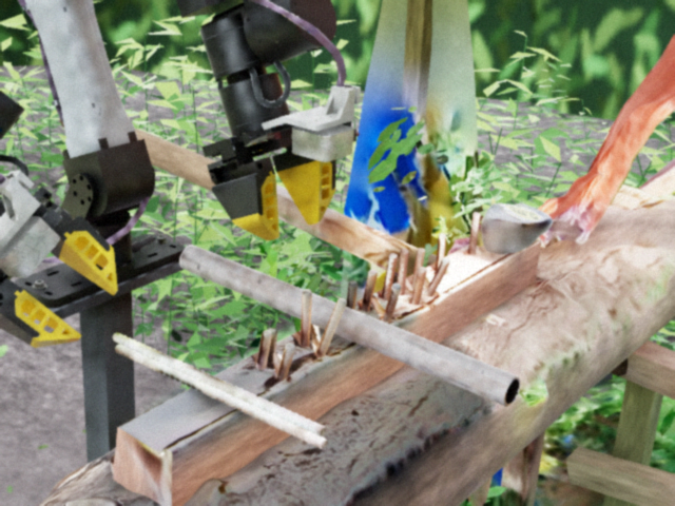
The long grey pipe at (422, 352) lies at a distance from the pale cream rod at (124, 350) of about 25.8 cm.
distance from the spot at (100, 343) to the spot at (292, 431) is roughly 45.3 cm
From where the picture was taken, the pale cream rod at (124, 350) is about 89.1 cm away.
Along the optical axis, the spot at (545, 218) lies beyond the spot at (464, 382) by 30.6 cm.
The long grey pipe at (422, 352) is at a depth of 88.1 cm.
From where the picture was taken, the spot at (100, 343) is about 116.6 cm away.
